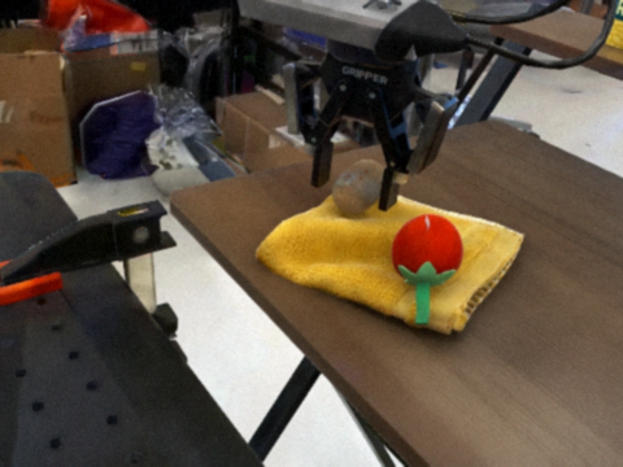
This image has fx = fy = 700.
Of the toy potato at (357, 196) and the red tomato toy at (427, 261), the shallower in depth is the red tomato toy.
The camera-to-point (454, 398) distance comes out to 44.8 cm.
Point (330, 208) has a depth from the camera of 61.1 cm.
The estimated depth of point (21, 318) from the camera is 36.4 cm.
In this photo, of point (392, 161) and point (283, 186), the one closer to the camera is point (392, 161).
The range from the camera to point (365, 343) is 48.9 cm.
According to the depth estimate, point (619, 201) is 70.6 cm from the camera.
